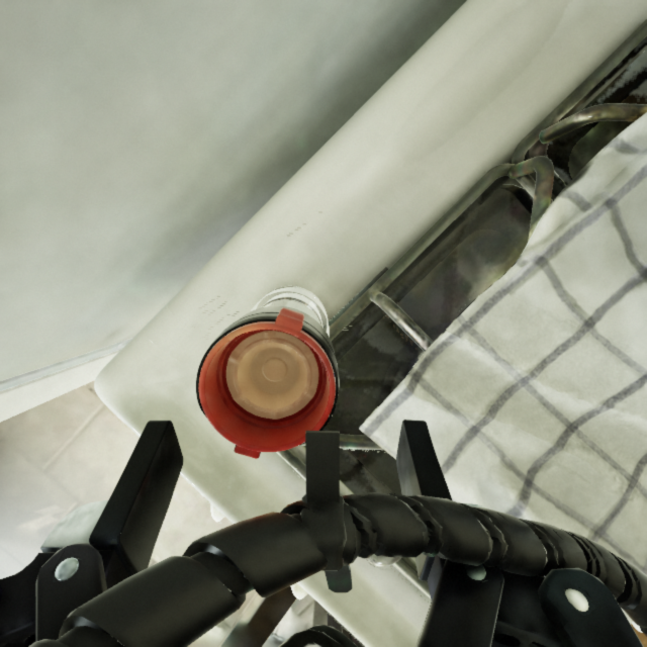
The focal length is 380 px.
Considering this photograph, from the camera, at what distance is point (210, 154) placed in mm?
189

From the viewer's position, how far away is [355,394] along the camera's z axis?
25.4 centimetres

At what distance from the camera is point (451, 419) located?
7.24 inches

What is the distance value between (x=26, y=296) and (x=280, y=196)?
0.12 meters

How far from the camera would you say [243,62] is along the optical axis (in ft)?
0.49

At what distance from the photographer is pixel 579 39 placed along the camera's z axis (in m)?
0.21

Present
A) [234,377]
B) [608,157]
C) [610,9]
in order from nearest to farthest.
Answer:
[234,377] < [608,157] < [610,9]

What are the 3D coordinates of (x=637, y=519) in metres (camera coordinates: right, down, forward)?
(0.152, 0.095, 0.186)

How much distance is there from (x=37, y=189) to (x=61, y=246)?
0.04m

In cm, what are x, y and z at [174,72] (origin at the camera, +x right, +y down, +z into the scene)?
(-4.9, -8.2, 12.6)

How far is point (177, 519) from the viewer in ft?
4.02

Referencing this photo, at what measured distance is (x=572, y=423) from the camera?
18.9 centimetres

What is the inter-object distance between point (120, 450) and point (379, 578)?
1182 mm

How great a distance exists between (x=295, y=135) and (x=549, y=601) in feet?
0.88

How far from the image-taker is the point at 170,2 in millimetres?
104

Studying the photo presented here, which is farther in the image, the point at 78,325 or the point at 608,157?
the point at 78,325
